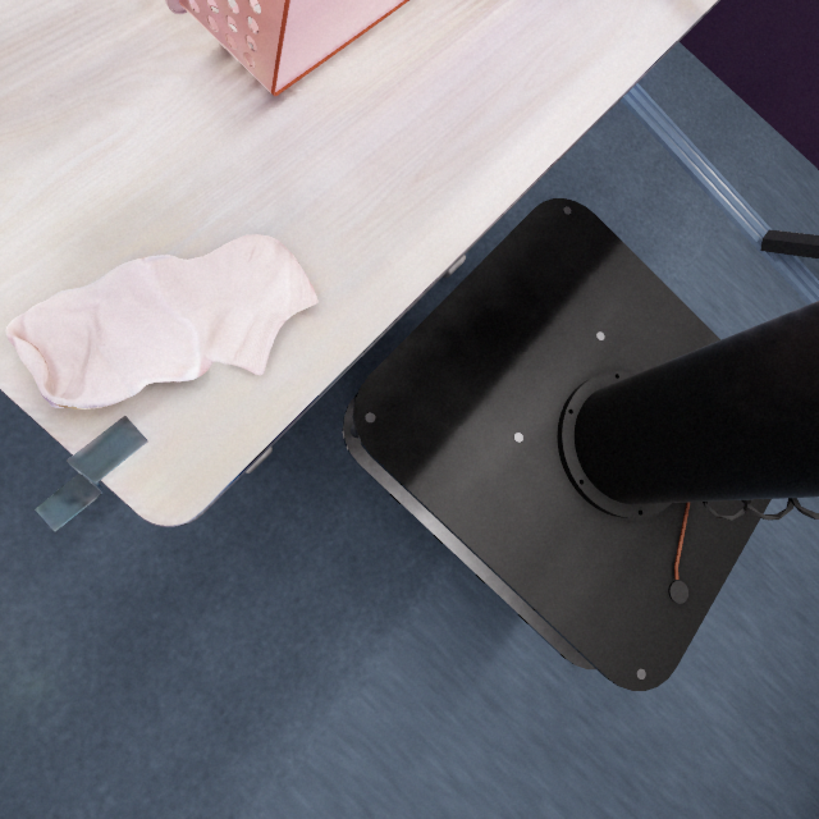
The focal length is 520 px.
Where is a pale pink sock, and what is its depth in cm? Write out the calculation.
Pixel: (83, 328)
Edge pixels: (148, 256), (176, 381)
Span in pixels = √((176 − 148)² + (381 − 256)²) = 128 px
Actual span ≈ 8.3 cm
Depth = focal length × actual span ÷ span in pixels = 520 × 8.3 ÷ 128 = 33.7 cm
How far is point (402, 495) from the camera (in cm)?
70.0
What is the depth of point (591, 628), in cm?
62.7
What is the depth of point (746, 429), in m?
0.42
